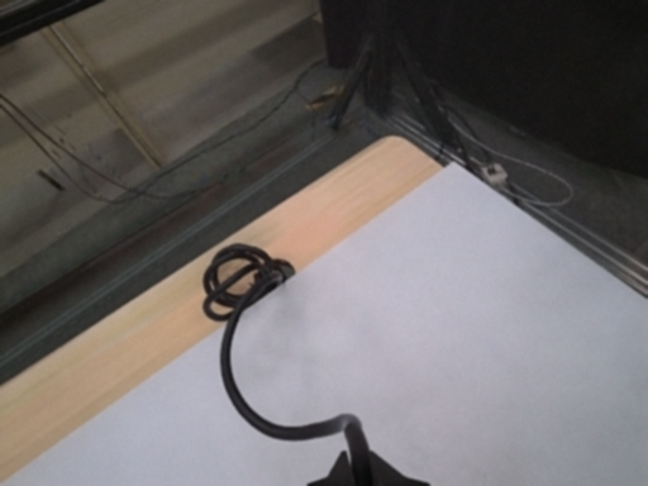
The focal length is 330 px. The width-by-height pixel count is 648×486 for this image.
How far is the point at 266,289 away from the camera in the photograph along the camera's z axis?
34.4 centimetres

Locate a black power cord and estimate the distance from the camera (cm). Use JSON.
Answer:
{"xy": [358, 444], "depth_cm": 11.5}

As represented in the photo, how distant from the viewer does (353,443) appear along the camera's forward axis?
11.6 cm

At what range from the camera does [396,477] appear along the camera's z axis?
9.0 centimetres

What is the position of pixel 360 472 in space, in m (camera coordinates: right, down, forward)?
(0.011, 0.072, 0.103)

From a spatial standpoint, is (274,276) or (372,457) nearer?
(372,457)

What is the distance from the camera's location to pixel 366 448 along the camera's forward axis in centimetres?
11.4

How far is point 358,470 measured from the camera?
104mm

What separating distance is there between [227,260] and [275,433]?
0.170m

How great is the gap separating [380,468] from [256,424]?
4.95 inches

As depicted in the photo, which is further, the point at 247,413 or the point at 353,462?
the point at 247,413

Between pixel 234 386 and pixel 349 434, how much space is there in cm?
12.4

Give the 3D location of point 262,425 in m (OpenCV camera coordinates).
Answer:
(-0.037, 0.109, 0.197)

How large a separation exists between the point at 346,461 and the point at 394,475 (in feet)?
0.059

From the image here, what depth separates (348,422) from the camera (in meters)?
0.132

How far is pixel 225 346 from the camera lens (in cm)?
23.9

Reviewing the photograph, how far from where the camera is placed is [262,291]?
0.344 meters

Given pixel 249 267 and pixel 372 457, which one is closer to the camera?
pixel 372 457
